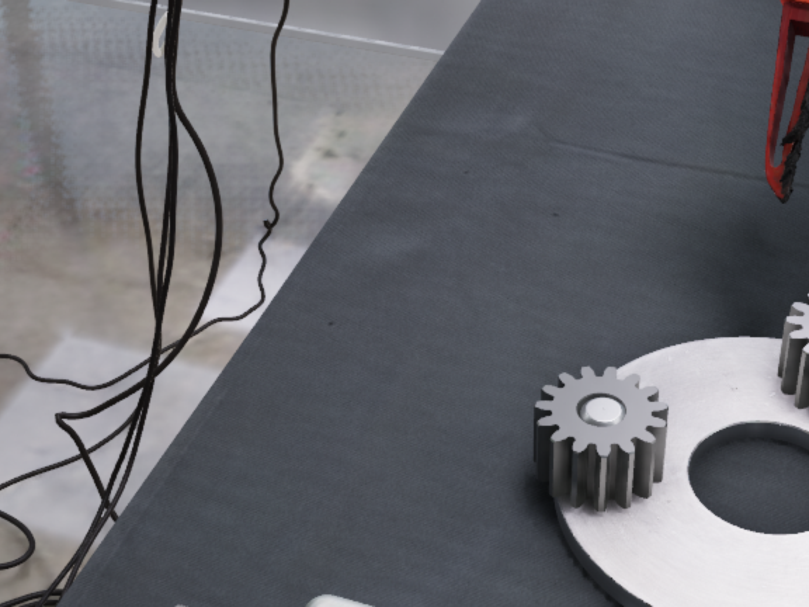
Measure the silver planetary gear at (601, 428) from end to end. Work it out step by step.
Physical size: about 4.4 cm
Edges: (601, 376), (601, 511)
Size in the image = 511 - 376 = 135 px
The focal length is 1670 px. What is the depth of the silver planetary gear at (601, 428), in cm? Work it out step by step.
Depth = focal length * physical size / size in the image = 1670 * 4.4 / 135 = 54.4 cm
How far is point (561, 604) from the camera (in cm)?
51.2
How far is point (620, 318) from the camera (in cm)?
61.5
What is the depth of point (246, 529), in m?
0.544
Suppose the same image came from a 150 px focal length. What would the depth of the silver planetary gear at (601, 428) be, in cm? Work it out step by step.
Depth = focal length * physical size / size in the image = 150 * 4.4 / 135 = 4.9 cm
